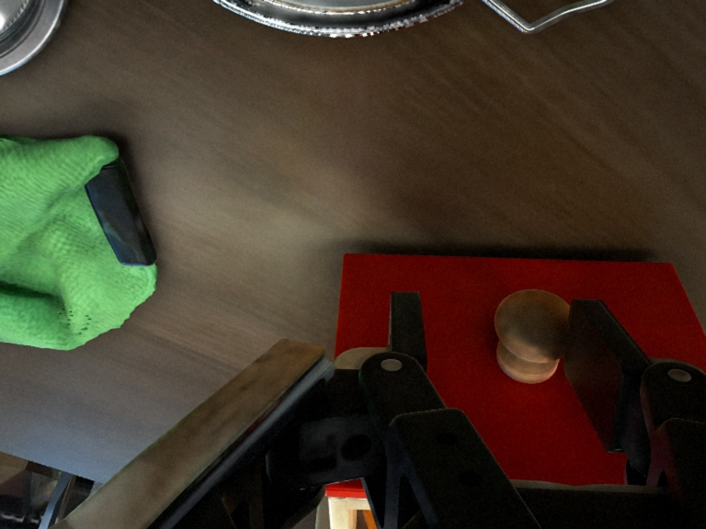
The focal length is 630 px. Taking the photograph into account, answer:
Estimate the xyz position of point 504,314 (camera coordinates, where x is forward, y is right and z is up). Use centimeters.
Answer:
(17.6, 4.2, -1.4)

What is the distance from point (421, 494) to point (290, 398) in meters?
0.032

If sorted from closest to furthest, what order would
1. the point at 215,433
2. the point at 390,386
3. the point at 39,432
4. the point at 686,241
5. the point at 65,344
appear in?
the point at 215,433
the point at 390,386
the point at 686,241
the point at 65,344
the point at 39,432

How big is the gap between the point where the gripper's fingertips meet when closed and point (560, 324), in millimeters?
20

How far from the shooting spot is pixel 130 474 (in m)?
0.084

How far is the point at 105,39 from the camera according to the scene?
0.179 meters

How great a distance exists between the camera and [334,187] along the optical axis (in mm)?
214

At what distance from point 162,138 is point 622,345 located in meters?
0.148

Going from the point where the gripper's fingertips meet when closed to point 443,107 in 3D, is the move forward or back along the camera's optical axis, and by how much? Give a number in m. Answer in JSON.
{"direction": "forward", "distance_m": 0.021}

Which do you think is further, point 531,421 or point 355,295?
point 355,295

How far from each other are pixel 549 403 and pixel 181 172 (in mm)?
137

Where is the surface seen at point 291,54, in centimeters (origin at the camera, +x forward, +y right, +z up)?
(18.0, -1.7, 5.9)

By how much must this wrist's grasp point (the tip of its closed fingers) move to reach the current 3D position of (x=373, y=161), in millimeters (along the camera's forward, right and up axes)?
(37, -30, 50)

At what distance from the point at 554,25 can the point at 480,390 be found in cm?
10.2

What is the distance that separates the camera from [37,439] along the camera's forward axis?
0.354 metres

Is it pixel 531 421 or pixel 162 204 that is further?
pixel 162 204

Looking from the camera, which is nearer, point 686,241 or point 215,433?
point 215,433

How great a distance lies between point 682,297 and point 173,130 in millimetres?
173

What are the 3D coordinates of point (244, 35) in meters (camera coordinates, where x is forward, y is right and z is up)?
(0.176, -0.030, 0.064)

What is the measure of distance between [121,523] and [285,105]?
0.140 m

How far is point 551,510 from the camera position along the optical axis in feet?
0.293

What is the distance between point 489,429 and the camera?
17.2cm

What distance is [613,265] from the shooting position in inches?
8.62

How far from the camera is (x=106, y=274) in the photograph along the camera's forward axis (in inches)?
9.57

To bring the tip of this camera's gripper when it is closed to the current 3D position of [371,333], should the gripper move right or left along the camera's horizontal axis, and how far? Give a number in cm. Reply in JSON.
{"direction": "left", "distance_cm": 3.1}

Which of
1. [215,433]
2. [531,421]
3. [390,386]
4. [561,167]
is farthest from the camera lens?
[561,167]

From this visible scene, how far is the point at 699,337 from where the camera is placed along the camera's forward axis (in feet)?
0.642
